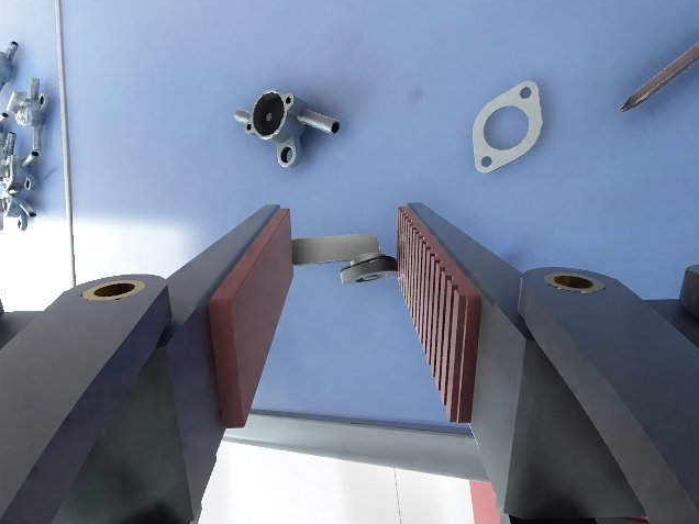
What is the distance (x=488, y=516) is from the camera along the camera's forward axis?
822mm

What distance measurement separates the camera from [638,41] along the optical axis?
11.4 centimetres

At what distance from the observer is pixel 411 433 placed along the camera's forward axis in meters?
0.149

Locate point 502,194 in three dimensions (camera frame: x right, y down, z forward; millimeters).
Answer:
(49, -21, 134)

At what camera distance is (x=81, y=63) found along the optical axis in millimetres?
287

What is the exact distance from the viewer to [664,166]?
0.111 metres

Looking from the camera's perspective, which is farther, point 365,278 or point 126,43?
point 126,43

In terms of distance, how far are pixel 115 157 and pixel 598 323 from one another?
29.0cm

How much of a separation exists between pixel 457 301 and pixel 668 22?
0.111 metres

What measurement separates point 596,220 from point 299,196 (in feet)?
0.365

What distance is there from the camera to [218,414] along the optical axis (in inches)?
2.38

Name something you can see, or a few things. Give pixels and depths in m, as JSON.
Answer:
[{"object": "small screwdriver", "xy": [653, 87], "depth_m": 0.105}, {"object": "grey flat metal gasket", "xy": [514, 153], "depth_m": 0.130}, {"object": "grey metal tap lever", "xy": [366, 258], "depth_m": 0.119}, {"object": "fuel tap", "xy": [21, 108], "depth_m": 0.318}]

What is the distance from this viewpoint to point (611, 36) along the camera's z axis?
4.63 inches

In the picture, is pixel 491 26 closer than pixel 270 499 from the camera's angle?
Yes

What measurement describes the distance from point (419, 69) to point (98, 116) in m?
0.228

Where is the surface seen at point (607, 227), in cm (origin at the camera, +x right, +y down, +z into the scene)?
(7.3, -1.0, 11.8)

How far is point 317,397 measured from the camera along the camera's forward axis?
17.4 centimetres

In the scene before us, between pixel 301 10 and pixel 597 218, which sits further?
pixel 301 10
